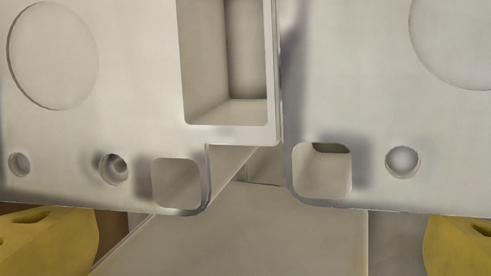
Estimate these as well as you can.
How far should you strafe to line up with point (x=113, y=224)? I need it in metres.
left: 0.055 m
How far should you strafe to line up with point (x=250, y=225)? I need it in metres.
left: 0.003 m
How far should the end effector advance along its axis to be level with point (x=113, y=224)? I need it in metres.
0.036 m
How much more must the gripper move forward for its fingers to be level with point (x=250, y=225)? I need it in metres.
0.007 m
